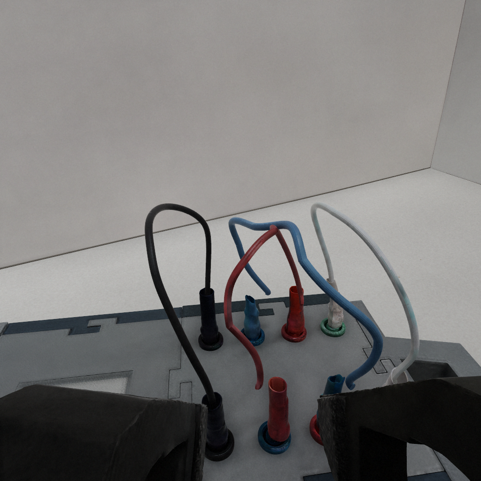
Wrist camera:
Query: sideways offset the surface at x=94, y=264 vs gripper
Result: 18 centimetres to the left
Query: How far above or below the gripper's pointing line is the surface at x=94, y=264 in the wrist camera image?
Result: 7 centimetres up
Query: 4 centimetres forward along the gripper axis — would that still leave it short of the surface at x=41, y=360? Yes or no?
Result: yes
Query: Looking at the gripper, is the surface at x=41, y=360 off to its left or its right?
Result: left
Query: How far is the surface at x=131, y=302 displaced sideways from the gripper fingers?
Result: 11 centimetres to the left
Query: Does pointing the jaws straight at the surface at x=131, y=302 require an upward or a downward shift in the gripper camera image?
Result: up
